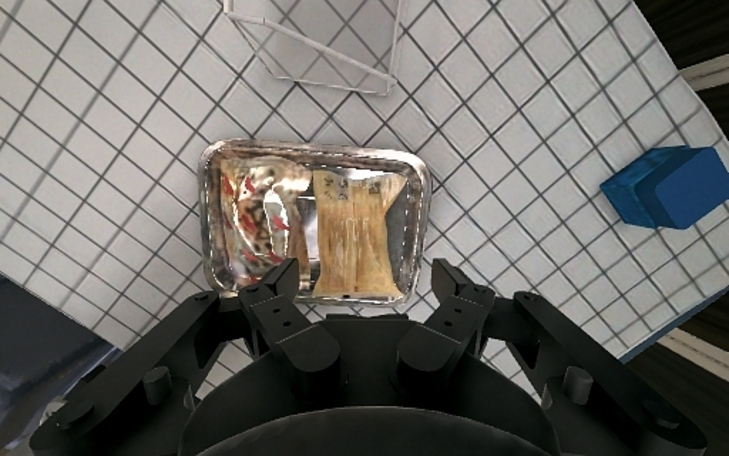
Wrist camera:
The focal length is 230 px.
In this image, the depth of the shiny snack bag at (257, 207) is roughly 10 inches.
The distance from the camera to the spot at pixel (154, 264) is 11 inches.
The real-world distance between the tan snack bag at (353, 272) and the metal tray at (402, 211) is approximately 4 inches.
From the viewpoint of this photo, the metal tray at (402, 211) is 11 inches away.
